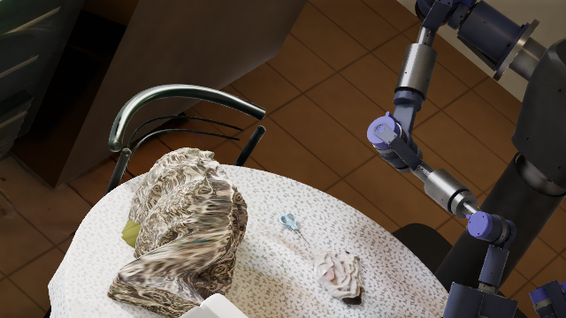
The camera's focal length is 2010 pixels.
Depth estimate for the patterned cloth at (x=191, y=187), please.
A: 24 feet
B: 14 feet
C: 5 feet
D: 9 feet
-> B
What distance is the light blue scissors at (x=292, y=224) from the camera at?
A: 16 feet
B: 23 feet
-> A
how far is the chair at (x=240, y=103) from the light blue scissors at (x=292, y=224) in real life
A: 1 foot
B: 2 feet
-> A
Need the closer of the point at (x=369, y=182) and the chair at (x=240, y=103) to the camera.
A: the chair at (x=240, y=103)
B: the point at (x=369, y=182)
-> A
I'm wondering how far the point at (x=224, y=34) is from the patterned cloth at (x=191, y=187).
A: 11 feet
B: 5 feet
C: 2 feet
-> B
Is the point at (x=203, y=71) more distant from the camera than 27 feet?
A: Yes
B: No
-> B
What's the straight distance from the point at (x=49, y=303) over to the point at (x=369, y=182)?
A: 4 feet
B: 8 feet
C: 16 feet
-> A
